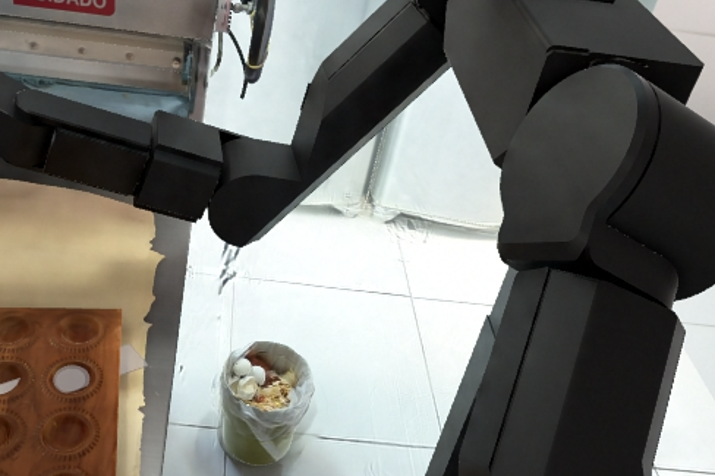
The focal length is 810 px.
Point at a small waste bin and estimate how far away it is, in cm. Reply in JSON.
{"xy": [264, 434], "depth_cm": 169.6}
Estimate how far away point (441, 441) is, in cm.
104.5
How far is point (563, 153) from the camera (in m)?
0.50
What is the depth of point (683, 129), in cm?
46.8
